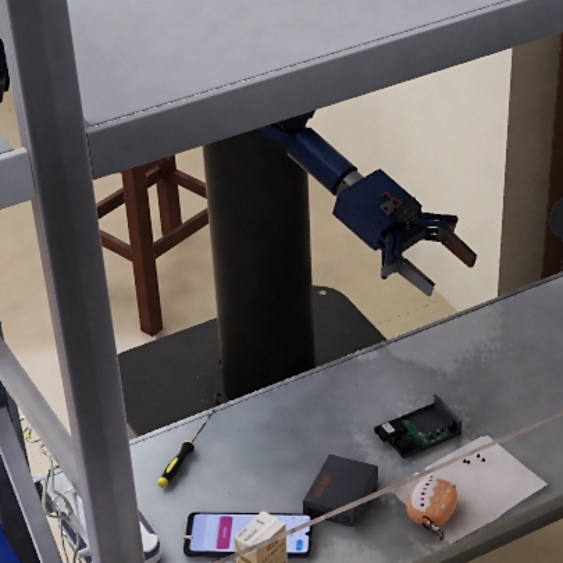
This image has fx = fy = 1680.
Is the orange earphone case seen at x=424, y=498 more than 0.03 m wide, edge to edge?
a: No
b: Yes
b
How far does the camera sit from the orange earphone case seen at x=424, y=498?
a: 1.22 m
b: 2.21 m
b
